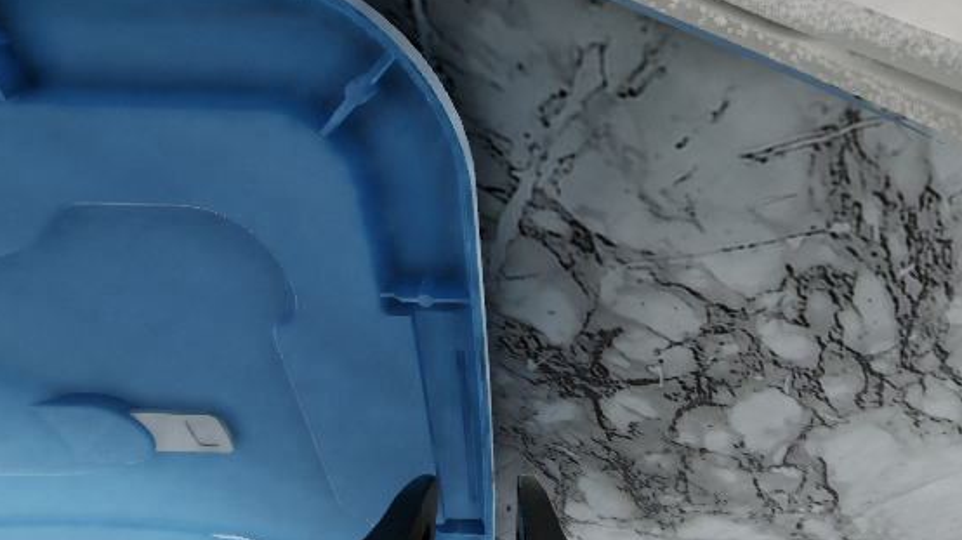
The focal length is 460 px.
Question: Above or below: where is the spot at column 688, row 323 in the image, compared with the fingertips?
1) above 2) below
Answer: 1

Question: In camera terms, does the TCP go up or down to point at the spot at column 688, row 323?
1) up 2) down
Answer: 1

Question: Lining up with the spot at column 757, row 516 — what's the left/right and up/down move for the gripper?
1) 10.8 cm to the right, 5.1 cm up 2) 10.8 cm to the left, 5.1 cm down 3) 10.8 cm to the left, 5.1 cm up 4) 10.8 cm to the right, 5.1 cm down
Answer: 4

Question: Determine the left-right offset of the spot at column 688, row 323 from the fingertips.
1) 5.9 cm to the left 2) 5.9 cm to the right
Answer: 2

